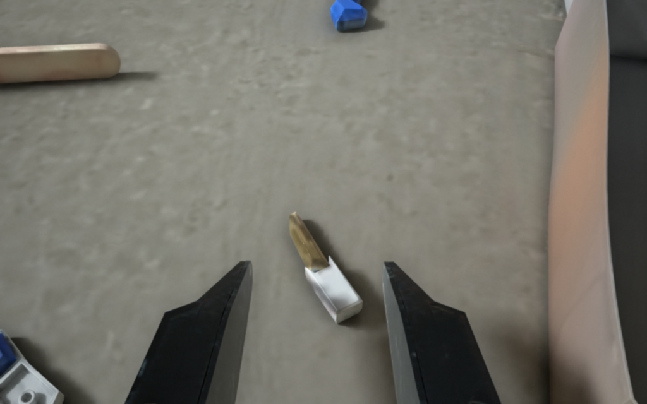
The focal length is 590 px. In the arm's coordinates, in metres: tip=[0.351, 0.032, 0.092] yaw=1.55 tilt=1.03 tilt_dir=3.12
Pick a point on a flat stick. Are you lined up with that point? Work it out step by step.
Flat stick: pixel (19, 65)
Spot straight below the gripper: (318, 314)
Offset right in the picture ~ -0.112 m
Offset up in the picture ~ 0.097 m
Picture right, in the arm's axes = (cos(yaw), sin(yaw)) = (cos(1.55), sin(1.55)) = (0.021, 1.000)
Picture up, in the arm's axes = (-sin(yaw), cos(yaw)) = (-1.000, 0.021)
Move = offset right * picture right + offset up * picture up = -0.112 * (0.021, 1.000) + 0.097 * (-1.000, 0.021) = (-0.099, -0.110) m
Goal = tip + move = (0.351, 0.032) + (-0.099, -0.110) = (0.252, -0.078) m
Distance to move = sqrt((-0.099)**2 + (-0.110)**2) = 0.148 m
Lined up (within 0.02 m)? 0.148 >= 0.02, so no
